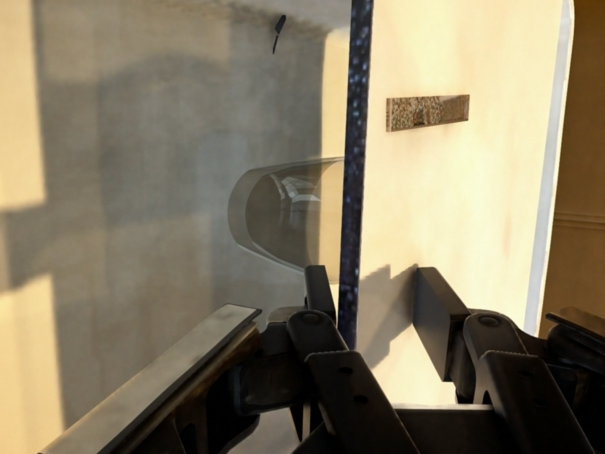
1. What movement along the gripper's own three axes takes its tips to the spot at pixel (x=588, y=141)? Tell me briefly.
That's 0.223 metres right, 0.016 metres up and 0.258 metres forward.
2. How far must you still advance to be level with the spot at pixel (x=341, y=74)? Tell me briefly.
Approx. 0.265 metres.
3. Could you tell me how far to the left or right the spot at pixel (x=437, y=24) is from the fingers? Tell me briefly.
Approximately 0.019 metres right.
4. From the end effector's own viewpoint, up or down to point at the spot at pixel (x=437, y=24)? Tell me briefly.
Shift up.
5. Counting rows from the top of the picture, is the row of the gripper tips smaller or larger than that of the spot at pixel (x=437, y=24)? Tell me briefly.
The row number is larger for the gripper tips.
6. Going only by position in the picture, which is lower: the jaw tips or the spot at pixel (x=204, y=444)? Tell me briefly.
In the picture, the spot at pixel (x=204, y=444) appears lower than the jaw tips.
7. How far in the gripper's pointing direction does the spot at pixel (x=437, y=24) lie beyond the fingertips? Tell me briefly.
About 0.013 metres, forward only.
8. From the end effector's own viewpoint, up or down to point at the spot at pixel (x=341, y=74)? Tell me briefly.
Up from the camera's view.
